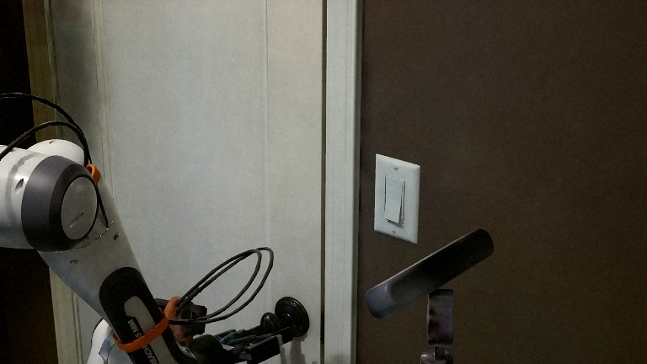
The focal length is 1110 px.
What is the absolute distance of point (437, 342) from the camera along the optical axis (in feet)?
3.459

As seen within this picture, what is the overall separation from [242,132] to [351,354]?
0.384 metres

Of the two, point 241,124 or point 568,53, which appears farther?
point 241,124

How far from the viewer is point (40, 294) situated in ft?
7.301

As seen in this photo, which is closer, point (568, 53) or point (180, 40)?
point (568, 53)

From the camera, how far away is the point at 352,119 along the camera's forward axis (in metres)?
1.569

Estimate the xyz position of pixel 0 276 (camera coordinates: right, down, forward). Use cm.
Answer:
(-66.6, 19.5, 229.7)

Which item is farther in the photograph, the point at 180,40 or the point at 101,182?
the point at 180,40

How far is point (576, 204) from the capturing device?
1400 millimetres

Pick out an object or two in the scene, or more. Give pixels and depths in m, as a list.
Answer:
- light switch (396,211): 1.573 m

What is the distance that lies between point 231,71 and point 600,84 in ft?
2.021

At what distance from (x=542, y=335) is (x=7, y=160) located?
2.418 ft

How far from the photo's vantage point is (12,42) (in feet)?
6.669

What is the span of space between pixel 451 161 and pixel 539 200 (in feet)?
0.442

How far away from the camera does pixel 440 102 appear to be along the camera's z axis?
1.483m

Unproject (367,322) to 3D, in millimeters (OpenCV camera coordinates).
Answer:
(67, 212, 1687)

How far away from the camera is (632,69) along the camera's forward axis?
51.16 inches

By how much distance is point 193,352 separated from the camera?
1.638 m
